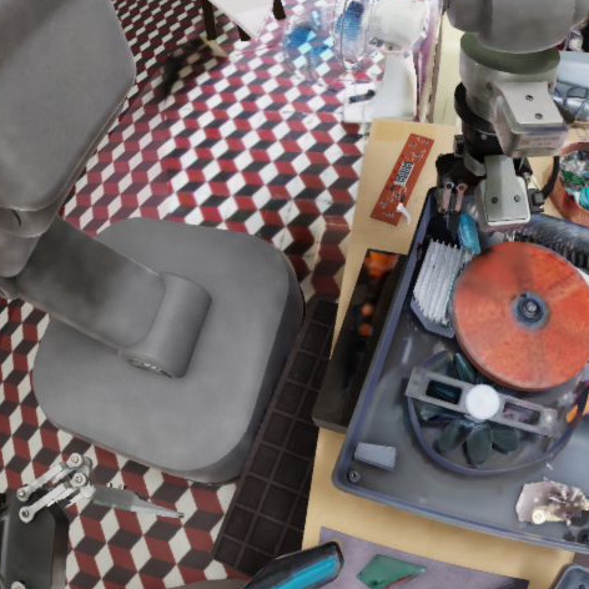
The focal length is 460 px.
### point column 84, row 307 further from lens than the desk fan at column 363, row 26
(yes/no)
no

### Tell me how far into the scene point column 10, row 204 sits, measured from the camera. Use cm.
35.7 cm

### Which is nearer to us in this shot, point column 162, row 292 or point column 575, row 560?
point column 575, row 560

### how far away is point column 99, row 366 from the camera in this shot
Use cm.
94.9 cm

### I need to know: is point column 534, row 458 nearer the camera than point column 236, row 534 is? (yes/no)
yes

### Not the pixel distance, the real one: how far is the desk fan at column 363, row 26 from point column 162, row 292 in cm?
95.9 cm

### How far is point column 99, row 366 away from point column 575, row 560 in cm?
93.5 cm

